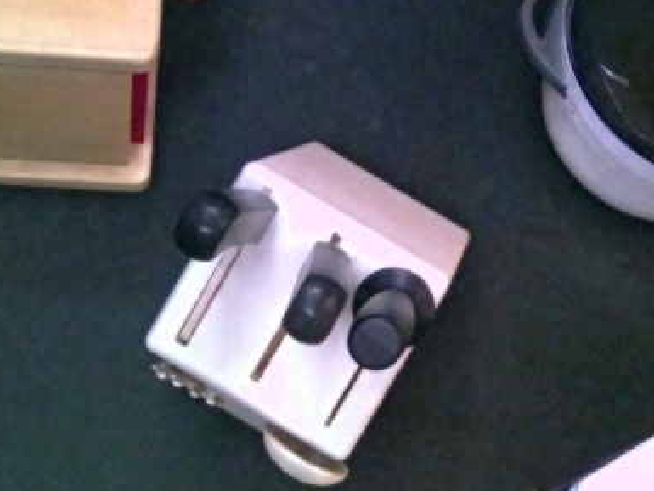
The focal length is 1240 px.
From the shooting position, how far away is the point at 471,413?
49.1 centimetres

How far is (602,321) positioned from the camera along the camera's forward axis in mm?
514

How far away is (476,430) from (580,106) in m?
0.135

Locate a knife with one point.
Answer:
(250, 220)

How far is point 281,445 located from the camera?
1.221ft

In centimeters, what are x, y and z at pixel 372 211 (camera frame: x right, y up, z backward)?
(1.5, 1.1, -40.1)

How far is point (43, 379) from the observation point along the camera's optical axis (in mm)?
472

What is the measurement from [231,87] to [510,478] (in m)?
0.198

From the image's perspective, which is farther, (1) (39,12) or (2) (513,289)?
(2) (513,289)

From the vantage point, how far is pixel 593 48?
18.90 inches

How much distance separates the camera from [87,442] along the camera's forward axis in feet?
1.528

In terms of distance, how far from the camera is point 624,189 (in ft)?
1.676

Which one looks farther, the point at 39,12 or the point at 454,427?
the point at 454,427

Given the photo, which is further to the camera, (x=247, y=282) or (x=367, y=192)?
(x=367, y=192)

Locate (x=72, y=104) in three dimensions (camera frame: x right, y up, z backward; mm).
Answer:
(-90, 50, -446)

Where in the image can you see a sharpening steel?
(394,323)

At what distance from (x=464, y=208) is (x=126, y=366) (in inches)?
6.06

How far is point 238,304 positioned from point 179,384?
0.099 feet

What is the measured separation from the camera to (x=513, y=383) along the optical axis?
498 mm
